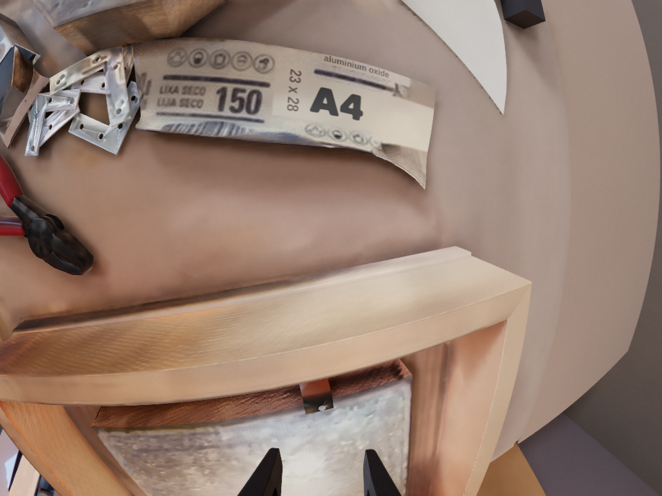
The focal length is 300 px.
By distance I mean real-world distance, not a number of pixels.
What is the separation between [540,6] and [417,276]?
235mm

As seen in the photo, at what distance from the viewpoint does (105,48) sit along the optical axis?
0.352ft

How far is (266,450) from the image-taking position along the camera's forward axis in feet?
0.473

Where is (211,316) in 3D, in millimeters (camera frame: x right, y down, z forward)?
(-58, 33, 136)

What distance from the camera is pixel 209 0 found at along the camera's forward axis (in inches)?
4.38

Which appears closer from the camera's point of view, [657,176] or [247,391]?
[247,391]

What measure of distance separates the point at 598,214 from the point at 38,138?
482 millimetres

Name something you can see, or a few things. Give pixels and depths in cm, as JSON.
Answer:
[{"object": "flat white pointed scrap", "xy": [463, 18], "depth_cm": 14.9}, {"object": "printed beige paper strip", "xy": [195, 94], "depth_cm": 13.1}]

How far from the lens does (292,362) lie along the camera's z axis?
4.10 inches

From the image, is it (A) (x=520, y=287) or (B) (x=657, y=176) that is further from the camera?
(B) (x=657, y=176)

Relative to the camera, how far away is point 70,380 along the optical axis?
85mm

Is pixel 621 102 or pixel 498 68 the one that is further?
pixel 621 102

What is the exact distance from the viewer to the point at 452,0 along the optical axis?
0.143m

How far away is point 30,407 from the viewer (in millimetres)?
99

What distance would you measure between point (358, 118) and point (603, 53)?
0.346 m

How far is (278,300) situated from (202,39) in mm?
145

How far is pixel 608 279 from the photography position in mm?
274

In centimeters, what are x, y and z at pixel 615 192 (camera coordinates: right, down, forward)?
(33.9, -6.6, 24.0)
